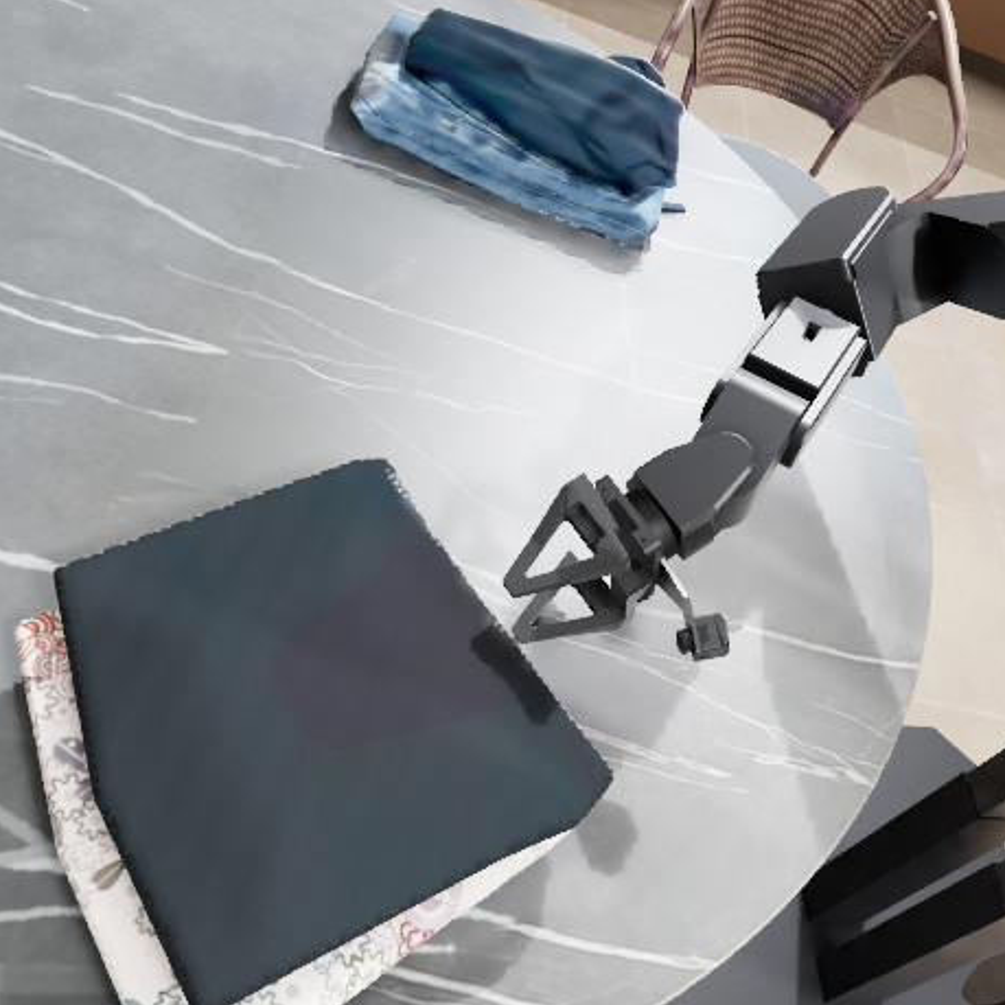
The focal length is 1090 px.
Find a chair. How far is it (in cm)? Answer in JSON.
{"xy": [881, 16], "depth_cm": 190.9}
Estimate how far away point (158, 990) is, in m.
0.556
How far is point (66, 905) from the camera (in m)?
0.607
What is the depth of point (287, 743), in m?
0.610
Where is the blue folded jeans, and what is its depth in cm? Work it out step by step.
Pixel: (428, 136)
Edges: (365, 58), (648, 251)
Apparent size = √((648 − 365)² + (251 − 58)²) = 343 px
Actual size ≈ 34.0 cm
Depth = focal length × actual size ÷ apparent size = 1090 × 34.0 ÷ 343 = 108.0 cm
